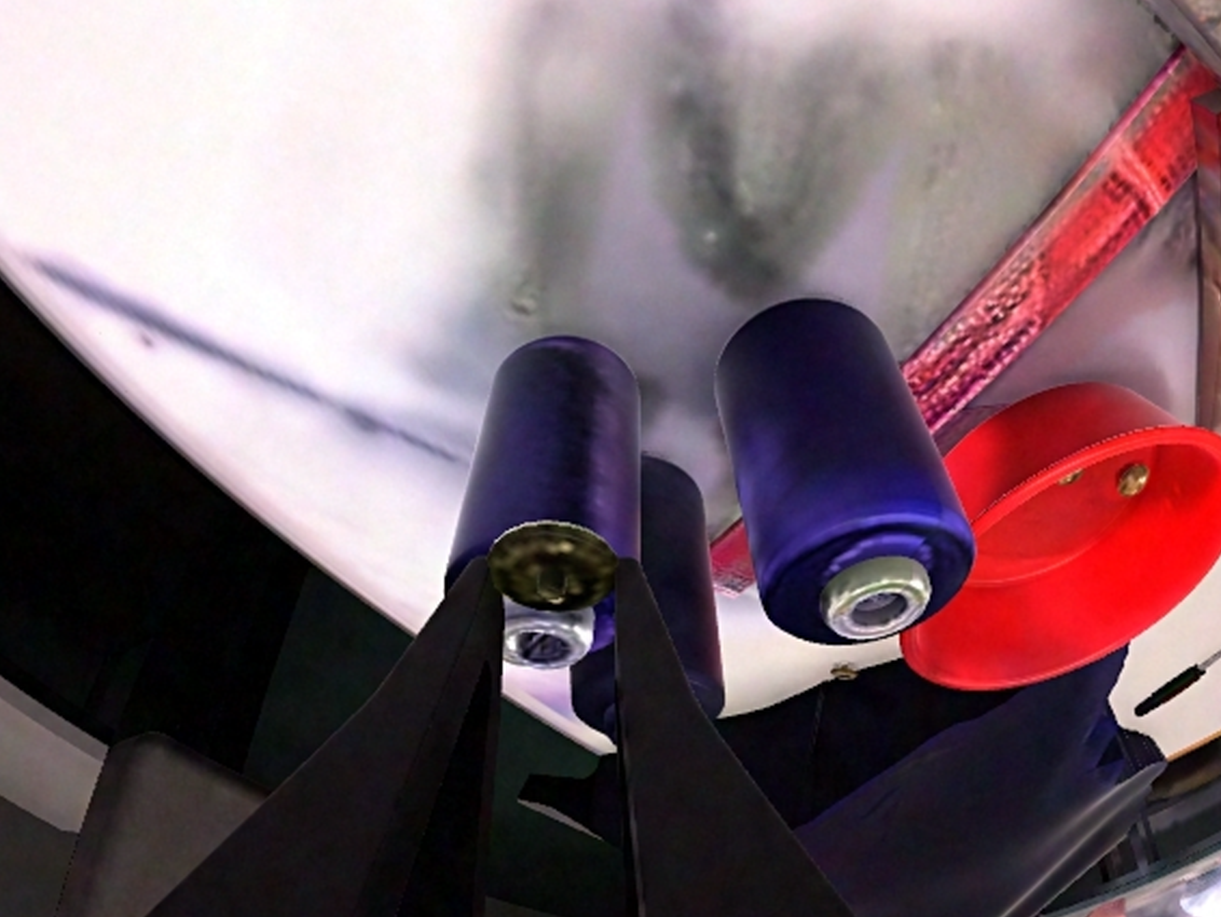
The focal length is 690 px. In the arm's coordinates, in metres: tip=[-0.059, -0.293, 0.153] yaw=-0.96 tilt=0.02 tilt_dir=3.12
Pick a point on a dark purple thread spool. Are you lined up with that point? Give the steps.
Dark purple thread spool: pixel (810, 480)
Where the gripper would land: (588, 245)
Offset right in the image ≈ 0.051 m
Offset up in the image ≈ -0.020 m
Image right, in the arm's axes = (cos(yaw), sin(yaw)) = (cos(-0.96), sin(-0.96)) = (0.574, -0.819)
Image up, in the arm's axes = (-sin(yaw), cos(yaw)) = (0.819, 0.574)
Move = offset right * image right + offset up * image up = 0.051 * (0.574, -0.819) + (-0.020) * (0.819, 0.574) = (0.013, -0.053) m
Target = tip + move = (-0.059, -0.293) + (0.013, -0.053) = (-0.046, -0.346) m
Length of the move = sqrt(0.013^2 + (-0.053)^2) = 0.055 m
Lined up (within 0.02 m)? 0.055 >= 0.02, so no
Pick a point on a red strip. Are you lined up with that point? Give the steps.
Red strip: pixel (1112, 178)
Where the gripper would land: (588, 245)
Offset right in the image ≈ 0.159 m
Offset up in the image ≈ 0.039 m
Image right, in the arm's axes = (cos(yaw), sin(yaw)) = (cos(-0.96), sin(-0.96)) = (0.574, -0.819)
Image up, in the arm's axes = (-sin(yaw), cos(yaw)) = (0.819, 0.574)
Move = offset right * image right + offset up * image up = 0.159 * (0.574, -0.819) + 0.039 * (0.819, 0.574) = (0.123, -0.108) m
Target = tip + move = (-0.059, -0.293) + (0.123, -0.108) = (0.064, -0.401) m
Length of the move = sqrt(0.123^2 + (-0.108)^2) = 0.164 m
Lined up (within 0.02 m)? 0.164 >= 0.02, so no
